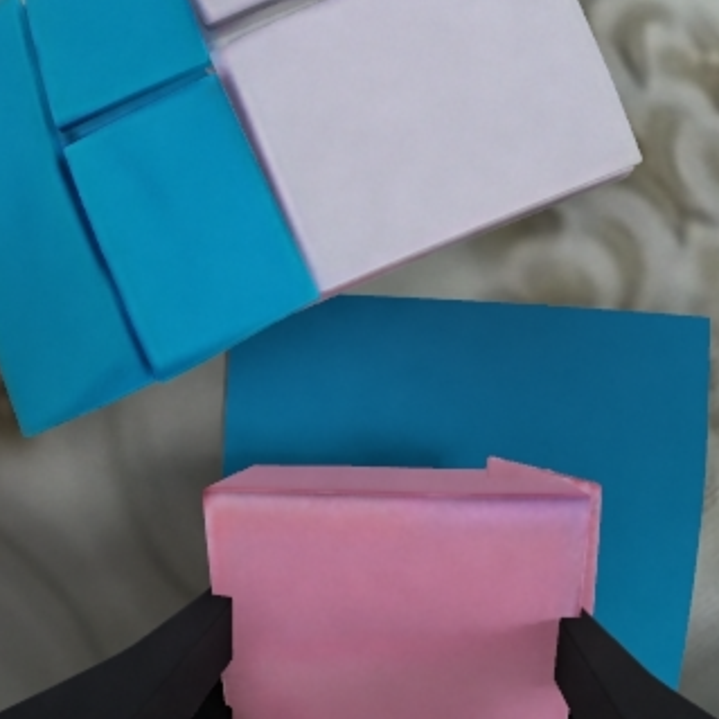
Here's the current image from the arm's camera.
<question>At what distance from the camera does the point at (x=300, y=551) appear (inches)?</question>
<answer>about 3.8 inches</answer>
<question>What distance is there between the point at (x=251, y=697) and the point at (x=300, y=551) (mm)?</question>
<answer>about 24 millimetres</answer>
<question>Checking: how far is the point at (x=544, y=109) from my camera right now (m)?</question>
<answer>about 0.144 metres</answer>
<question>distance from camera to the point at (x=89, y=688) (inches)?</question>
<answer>about 2.7 inches</answer>
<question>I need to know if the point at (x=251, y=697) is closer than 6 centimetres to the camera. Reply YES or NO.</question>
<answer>NO</answer>
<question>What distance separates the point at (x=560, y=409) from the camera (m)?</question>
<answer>about 0.151 metres</answer>
